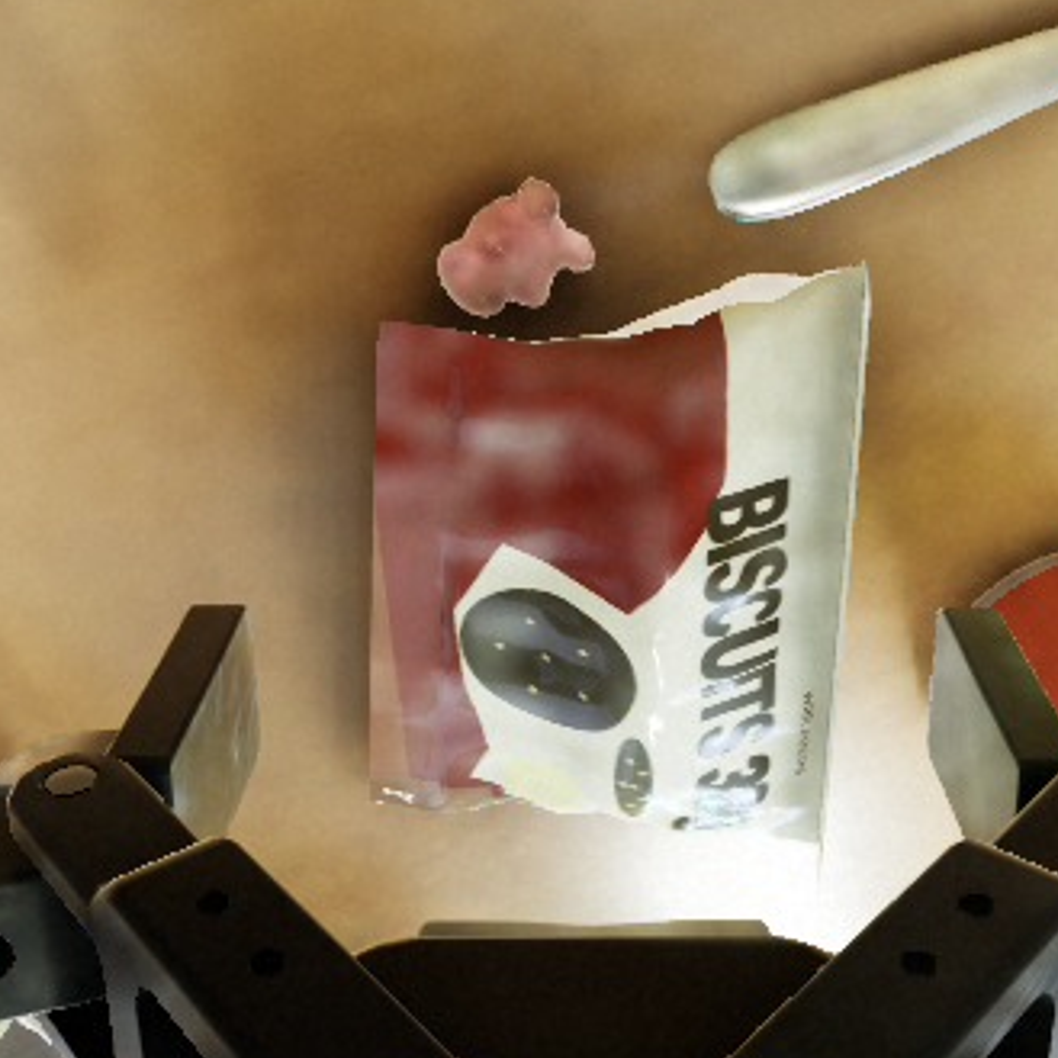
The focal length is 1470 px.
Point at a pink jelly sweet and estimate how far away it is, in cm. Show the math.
Pixel: (532, 246)
Endpoints: (450, 298), (562, 222)
Size in pixels = √((562 - 450)² + (298 - 222)²) = 135 px
True size ≈ 1.9 cm
Depth = focal length × true size / size in pixels = 1470 × 1.9 / 135 = 20.7 cm
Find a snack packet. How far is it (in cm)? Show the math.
Pixel: (583, 631)
Endpoints: (373, 543), (848, 577)
Size in pixels = √((848 - 373)² + (577 - 543)²) = 476 px
True size ≈ 6.8 cm
Depth = focal length × true size / size in pixels = 1470 × 6.8 / 476 = 21.0 cm
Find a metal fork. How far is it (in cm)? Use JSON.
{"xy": [892, 130], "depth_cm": 20.8}
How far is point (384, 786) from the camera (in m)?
0.239
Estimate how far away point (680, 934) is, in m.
0.123
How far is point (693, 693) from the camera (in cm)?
20.6
